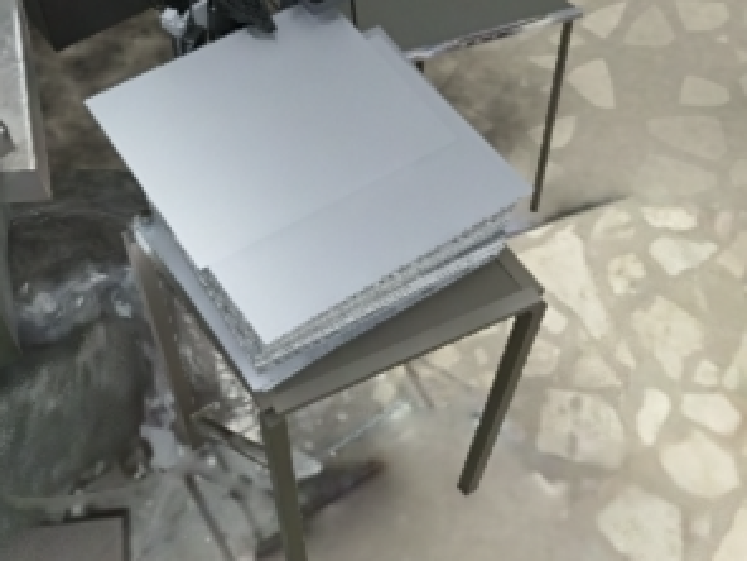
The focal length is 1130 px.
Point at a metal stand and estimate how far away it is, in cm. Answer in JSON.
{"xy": [394, 339], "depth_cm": 145.5}
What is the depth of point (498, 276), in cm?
150.1
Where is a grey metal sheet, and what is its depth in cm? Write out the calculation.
Position in the image: (230, 180)
Endpoints: (141, 185), (385, 61)
Size in the image = √((385 − 141)² + (185 − 61)²) = 274 px
True size ≈ 36.7 cm
Distance from the camera = focal length × true size / size in the image = 1130 × 36.7 / 274 = 151.4 cm
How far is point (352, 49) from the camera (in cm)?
151.5
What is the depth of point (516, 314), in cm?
147.5
